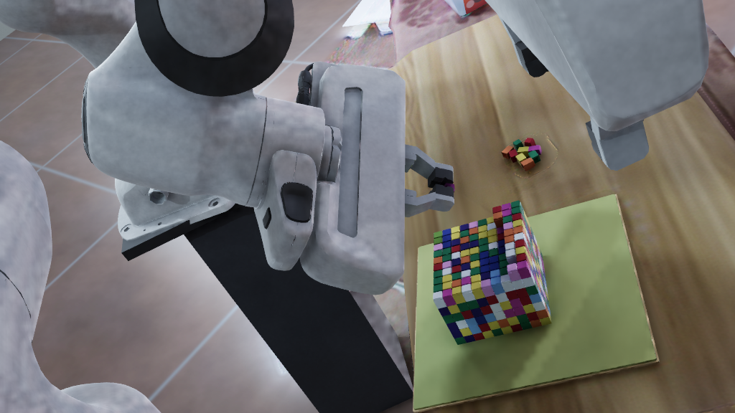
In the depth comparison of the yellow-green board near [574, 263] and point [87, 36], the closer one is the yellow-green board near [574, 263].
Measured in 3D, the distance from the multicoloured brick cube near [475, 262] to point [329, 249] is 0.132 meters.
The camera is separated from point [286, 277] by 1.101 meters.
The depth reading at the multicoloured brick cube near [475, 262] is 0.668 meters.
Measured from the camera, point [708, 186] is 0.711 meters away.
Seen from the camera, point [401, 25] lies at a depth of 1.219 meters.
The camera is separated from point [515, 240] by 0.654 meters.
